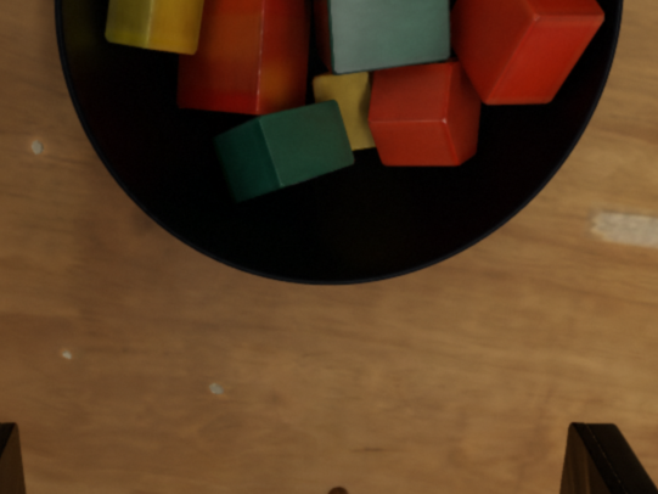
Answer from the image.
The spot at x=183, y=493 vs the yellow block at x=162, y=17: how much deeper into the scene is the first?
[a] 10.9 centimeters [b] 5.9 centimeters [c] 20.2 centimeters
Answer: [a] 10.9 centimeters
Can you estimate how far the spot at x=574, y=217 is from the yellow block at x=162, y=17?
[a] 9.6 centimeters [b] 18.7 centimeters
Answer: [b] 18.7 centimeters
How far from the camera would you say the teal cube at x=344, y=32 is?
[a] 66.3 centimeters [b] 32.6 centimeters
Answer: [b] 32.6 centimeters
At what distance from the camera does the red cube at x=248, y=72 appear?
[a] 6.5 centimeters [b] 11.1 centimeters [c] 32.2 centimeters [d] 18.9 centimeters
Answer: [c] 32.2 centimeters
